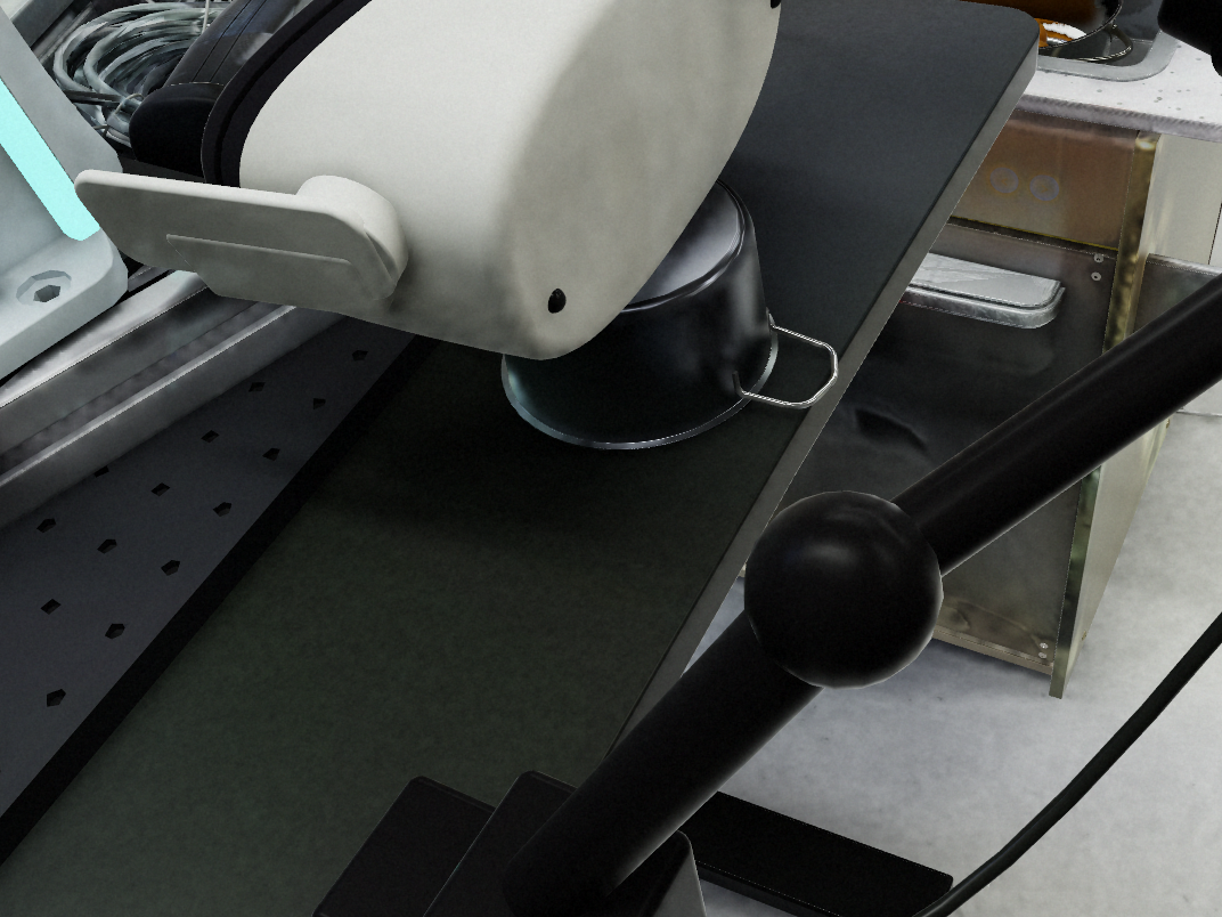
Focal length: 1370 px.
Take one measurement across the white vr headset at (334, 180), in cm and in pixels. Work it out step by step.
Real size ≈ 17.3 cm
Endpoints: (75, 180), (715, 180)
Apparent size = 715 − 75 = 640 px
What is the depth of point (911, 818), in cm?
113.3
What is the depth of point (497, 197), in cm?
31.7
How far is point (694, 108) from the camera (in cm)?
38.5
